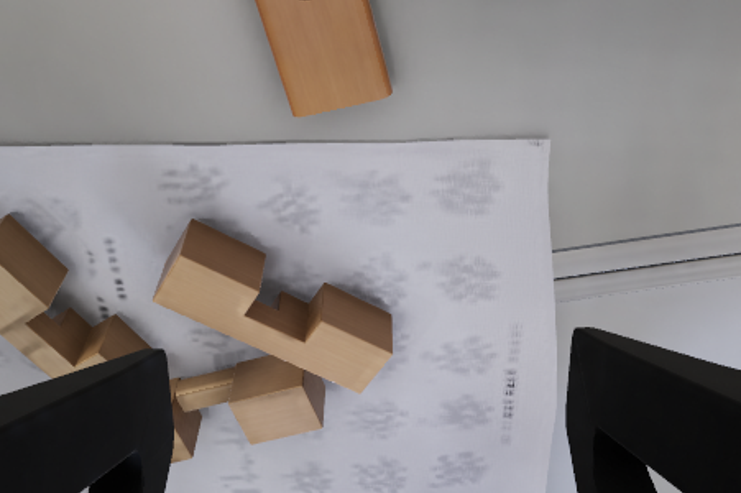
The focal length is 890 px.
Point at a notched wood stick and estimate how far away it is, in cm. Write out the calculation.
Pixel: (342, 336)
Edges: (167, 257), (386, 362)
Size in the image = √((386 − 167)² + (362 − 257)²) = 243 px
Physical size ≈ 7.1 cm
Depth = focal length × physical size / size in the image = 890 × 7.1 / 243 = 26.0 cm
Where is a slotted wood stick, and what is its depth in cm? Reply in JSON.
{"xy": [335, 50], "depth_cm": 22.8}
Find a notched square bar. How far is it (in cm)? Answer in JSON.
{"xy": [13, 293], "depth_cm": 25.4}
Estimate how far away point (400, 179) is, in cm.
25.8
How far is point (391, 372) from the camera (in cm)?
29.7
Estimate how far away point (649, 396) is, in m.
0.08
